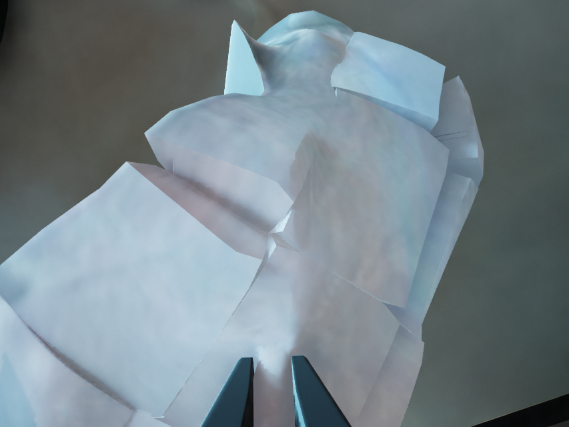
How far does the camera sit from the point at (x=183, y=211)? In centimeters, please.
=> 11.3 centimeters.
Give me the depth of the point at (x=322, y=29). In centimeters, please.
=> 20.1 centimeters.
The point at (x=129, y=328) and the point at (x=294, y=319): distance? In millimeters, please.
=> 42 millimeters.
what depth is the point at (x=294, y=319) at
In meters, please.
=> 0.108 meters.
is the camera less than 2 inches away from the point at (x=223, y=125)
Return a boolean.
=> False
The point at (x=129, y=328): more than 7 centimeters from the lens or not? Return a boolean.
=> True
